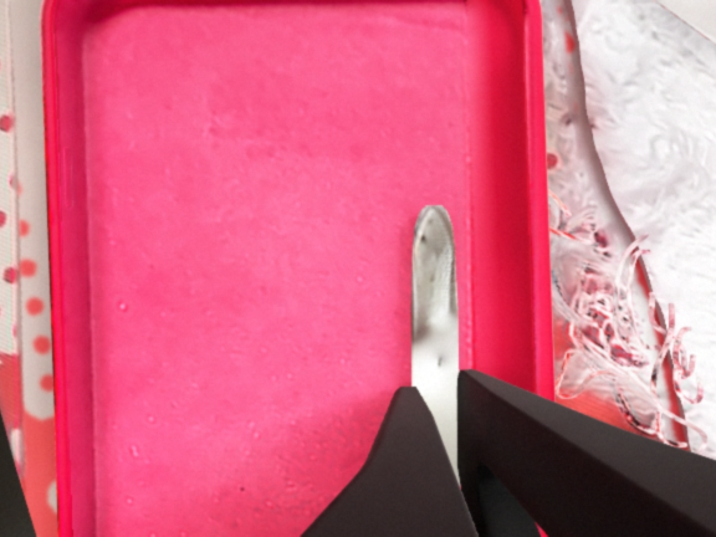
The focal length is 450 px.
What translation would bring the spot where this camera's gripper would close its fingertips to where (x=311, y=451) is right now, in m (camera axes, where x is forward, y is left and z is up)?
(0.004, 0.021, -0.008)

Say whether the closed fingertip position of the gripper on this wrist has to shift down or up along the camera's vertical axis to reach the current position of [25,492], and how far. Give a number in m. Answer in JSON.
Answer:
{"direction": "down", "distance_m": 0.017}

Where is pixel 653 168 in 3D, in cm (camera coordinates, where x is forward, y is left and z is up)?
(7.5, -4.9, 1.7)

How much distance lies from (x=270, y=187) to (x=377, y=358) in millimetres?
35

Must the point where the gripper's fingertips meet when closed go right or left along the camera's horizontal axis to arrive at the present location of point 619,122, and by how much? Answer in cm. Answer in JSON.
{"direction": "right", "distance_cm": 3.2}

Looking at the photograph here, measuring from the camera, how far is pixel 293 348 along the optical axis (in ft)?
0.256

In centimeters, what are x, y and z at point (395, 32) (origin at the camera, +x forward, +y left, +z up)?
(7.7, -0.7, 4.0)

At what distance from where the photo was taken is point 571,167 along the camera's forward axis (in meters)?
0.080

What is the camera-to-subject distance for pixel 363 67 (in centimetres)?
7.7

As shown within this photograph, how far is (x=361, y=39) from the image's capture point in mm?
77

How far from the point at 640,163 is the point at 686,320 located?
1.12 inches

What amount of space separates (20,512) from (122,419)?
1.025 metres

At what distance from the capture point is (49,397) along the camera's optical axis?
0.082 metres

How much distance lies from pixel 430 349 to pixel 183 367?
0.043 meters

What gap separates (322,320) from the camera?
7.8cm

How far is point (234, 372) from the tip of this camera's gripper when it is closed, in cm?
3.5

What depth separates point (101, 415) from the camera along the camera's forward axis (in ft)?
0.257

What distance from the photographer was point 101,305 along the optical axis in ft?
0.256

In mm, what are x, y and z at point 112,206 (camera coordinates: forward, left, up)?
(78, 42, 11)

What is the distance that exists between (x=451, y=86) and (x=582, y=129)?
0.99 inches

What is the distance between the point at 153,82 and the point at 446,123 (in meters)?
0.051

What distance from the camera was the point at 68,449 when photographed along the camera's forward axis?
7.0 centimetres
